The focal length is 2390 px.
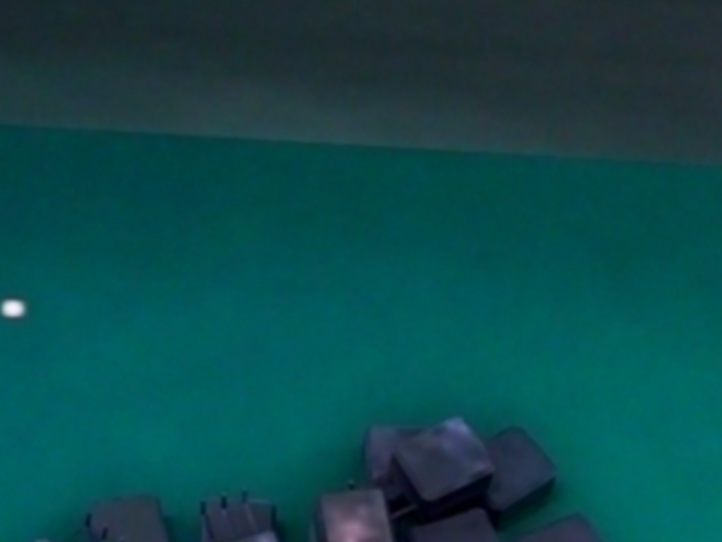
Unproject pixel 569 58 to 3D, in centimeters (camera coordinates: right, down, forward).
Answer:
(2.8, -2.9, 32.8)

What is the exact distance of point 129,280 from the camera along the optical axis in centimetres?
30.0

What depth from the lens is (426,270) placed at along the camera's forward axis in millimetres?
306

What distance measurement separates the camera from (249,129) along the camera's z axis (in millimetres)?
316

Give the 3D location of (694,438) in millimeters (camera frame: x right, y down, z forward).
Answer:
(41, 21, 295)

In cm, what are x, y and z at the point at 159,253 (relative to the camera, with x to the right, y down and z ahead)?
(-2.6, -0.2, 30.3)

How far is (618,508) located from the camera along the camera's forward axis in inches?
11.35

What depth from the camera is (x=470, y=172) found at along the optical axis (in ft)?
1.034

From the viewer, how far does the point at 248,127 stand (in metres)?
0.316

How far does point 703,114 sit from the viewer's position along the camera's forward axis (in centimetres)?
32.5

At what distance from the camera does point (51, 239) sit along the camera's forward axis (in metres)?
0.303

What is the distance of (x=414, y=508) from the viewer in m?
0.277
